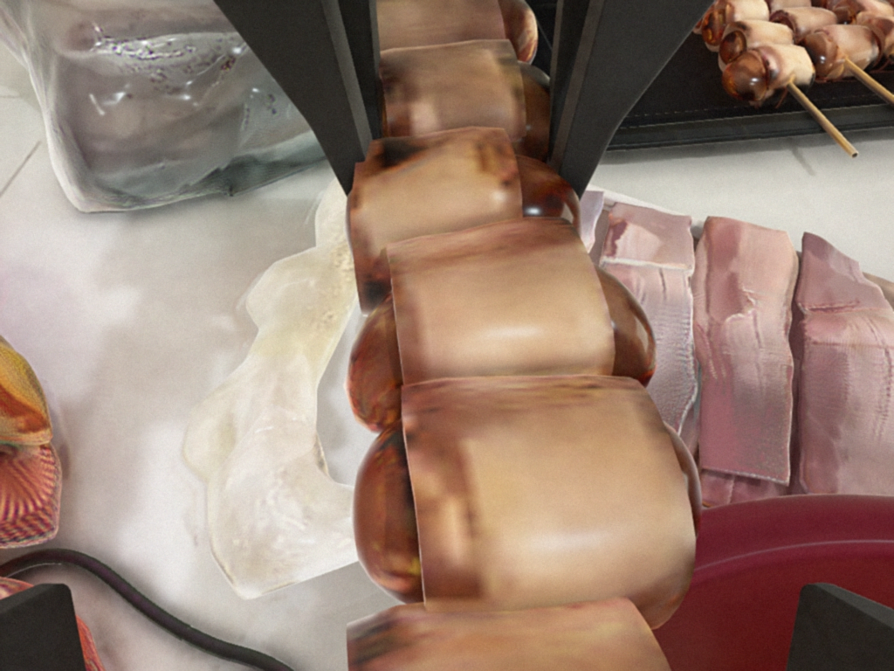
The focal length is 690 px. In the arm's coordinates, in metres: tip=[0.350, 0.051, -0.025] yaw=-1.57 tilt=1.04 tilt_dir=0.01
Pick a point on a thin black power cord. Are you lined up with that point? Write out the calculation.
Thin black power cord: pixel (103, 569)
Where the gripper would land if lowered straight down: (436, 643)
Error right in the image ≈ -0.126 m
Error up in the image ≈ 0.079 m
Image right, in the arm's axes = (cos(yaw), sin(yaw)) = (cos(-1.57), sin(-1.57)) = (0.001, -1.000)
Image up, in the arm's axes = (-sin(yaw), cos(yaw)) = (1.000, 0.001)
Move = error right · image right + error up · image up = -0.126 · (0.001, -1.000) + 0.079 · (1.000, 0.001) = (0.079, 0.126) m
New position = tip + move = (0.350, 0.051) + (0.079, 0.126) = (0.429, 0.177) m
Length of the move = √(0.079² + 0.126²) = 0.149 m
Lined up (within 0.02 m)? 0.149 ≥ 0.02, so no
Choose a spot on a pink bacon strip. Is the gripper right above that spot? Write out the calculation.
Pink bacon strip: pixel (743, 287)
Where the gripper would land if lowered straight down: (436, 643)
Error right in the image ≈ 0.134 m
Error up in the image ≈ 0.200 m
Image right, in the arm's axes = (cos(yaw), sin(yaw)) = (cos(-1.57), sin(-1.57)) = (0.001, -1.000)
Image up, in the arm's axes = (-sin(yaw), cos(yaw)) = (1.000, 0.001)
Move = error right · image right + error up · image up = 0.134 · (0.001, -1.000) + 0.200 · (1.000, 0.001) = (0.200, -0.134) m
New position = tip + move = (0.350, 0.051) + (0.200, -0.134) = (0.550, -0.083) m
Length of the move = √(0.200² + (-0.134)²) = 0.241 m
Lined up (within 0.02 m)? 0.241 ≥ 0.02, so no
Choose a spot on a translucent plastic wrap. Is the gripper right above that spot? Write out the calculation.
Translucent plastic wrap: pixel (256, 520)
Where the gripper would land if lowered straight down: (436, 643)
Error right in the image ≈ -0.066 m
Error up in the image ≈ 0.086 m
Image right, in the arm's axes = (cos(yaw), sin(yaw)) = (cos(-1.57), sin(-1.57)) = (0.001, -1.000)
Image up, in the arm's axes = (-sin(yaw), cos(yaw)) = (1.000, 0.001)
Move = error right · image right + error up · image up = -0.066 · (0.001, -1.000) + 0.086 · (1.000, 0.001) = (0.086, 0.066) m
New position = tip + move = (0.350, 0.051) + (0.086, 0.066) = (0.436, 0.117) m
Length of the move = √(0.086² + 0.066²) = 0.108 m
Lined up (within 0.02 m)? 0.108 ≥ 0.02, so no
